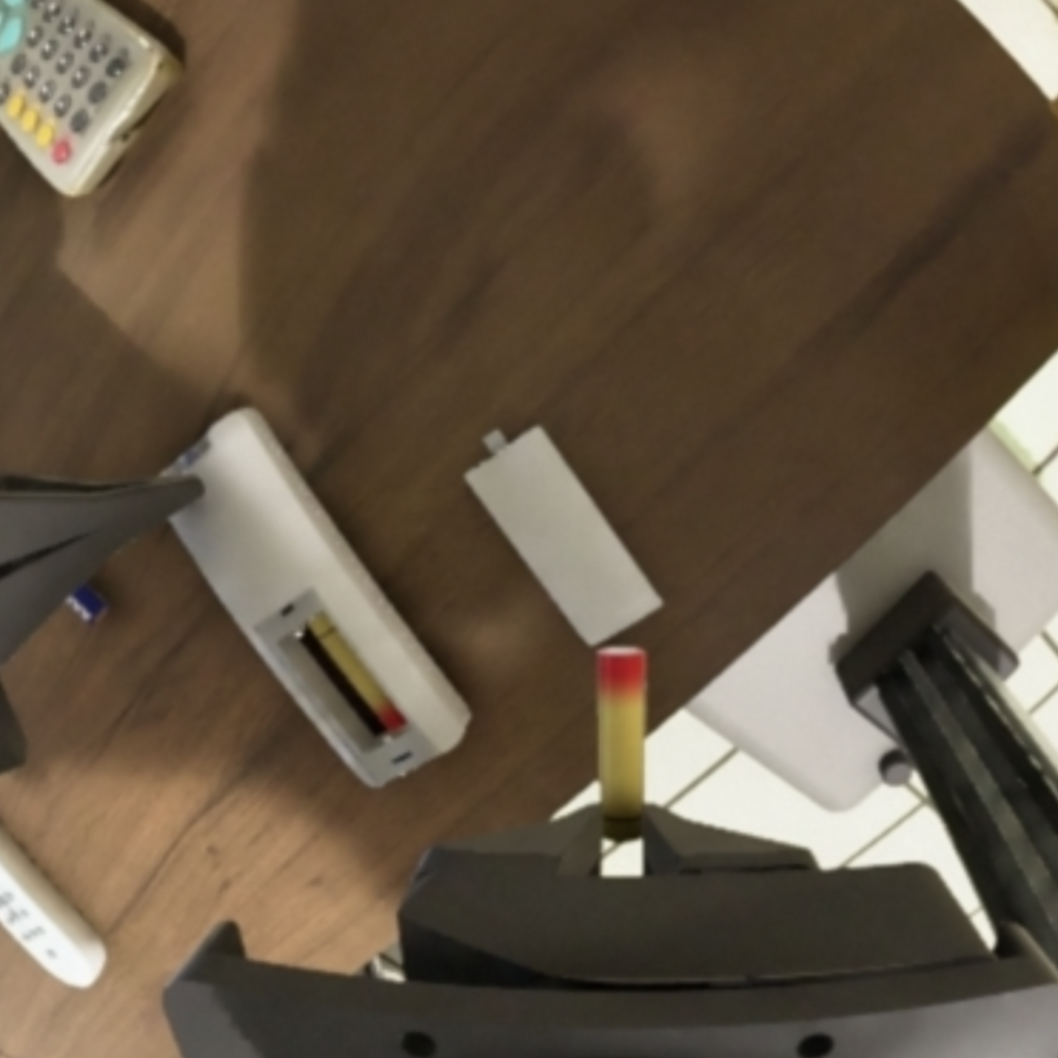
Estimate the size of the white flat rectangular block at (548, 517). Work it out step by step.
Actual size ≈ 7.0 cm
Edge pixels: (490, 433), (624, 627)
Apparent size = √((624 − 490)² + (627 − 433)²) = 236 px
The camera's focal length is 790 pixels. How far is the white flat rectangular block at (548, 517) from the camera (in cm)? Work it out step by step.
Depth = focal length × actual size / apparent size = 790 × 7.0 / 236 = 23.4 cm
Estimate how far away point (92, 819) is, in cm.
27.8
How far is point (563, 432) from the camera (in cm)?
22.0
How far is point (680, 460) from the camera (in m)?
0.222
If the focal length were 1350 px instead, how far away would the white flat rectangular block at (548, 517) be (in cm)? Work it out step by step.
Depth = focal length × actual size / apparent size = 1350 × 7.0 / 236 = 40.0 cm
